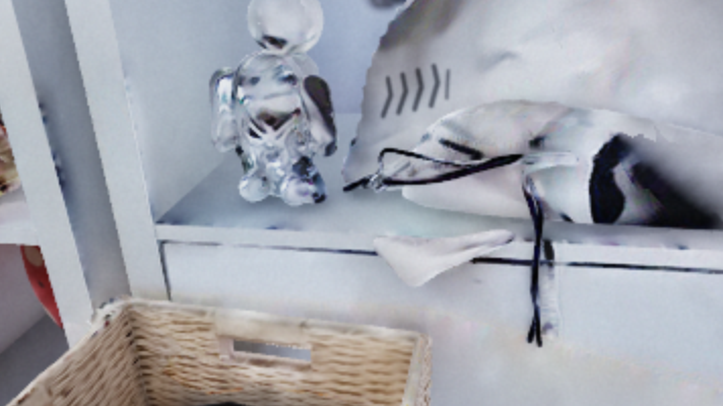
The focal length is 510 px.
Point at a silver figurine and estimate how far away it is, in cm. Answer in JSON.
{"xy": [281, 88], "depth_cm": 45.8}
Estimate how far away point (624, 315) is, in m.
0.423
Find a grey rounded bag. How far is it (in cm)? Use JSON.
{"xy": [520, 116], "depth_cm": 41.8}
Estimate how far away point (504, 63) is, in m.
0.488
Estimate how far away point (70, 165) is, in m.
0.440
